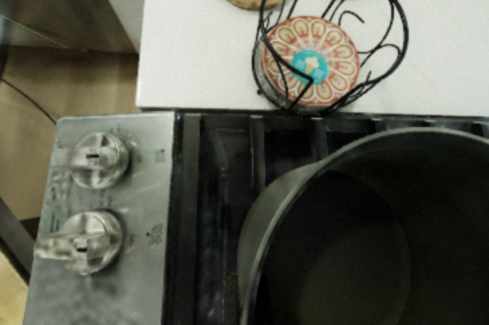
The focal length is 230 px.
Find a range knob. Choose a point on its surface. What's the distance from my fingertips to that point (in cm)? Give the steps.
Where the fingertips would meet: at (244, 287), depth ≈ 11.5 cm
Range knob: at (102, 245), depth ≈ 18.7 cm
Ahead = object depth − fingertip depth = 18.7 − 11.5 = 7.2 cm
Right of the fingertips ≈ -11.1 cm
Down from the fingertips ≈ 1.4 cm
Total distance = √(ahead² + right² + down²) = √(7.2² + (-11.1)² + 1.4²) = 13.3 cm
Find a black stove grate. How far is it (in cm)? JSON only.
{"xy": [315, 127], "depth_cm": 22.1}
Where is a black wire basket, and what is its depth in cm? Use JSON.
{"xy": [394, 67], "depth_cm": 17.9}
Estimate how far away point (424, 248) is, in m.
0.183
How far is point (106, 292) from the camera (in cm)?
20.3
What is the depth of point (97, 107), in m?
1.143
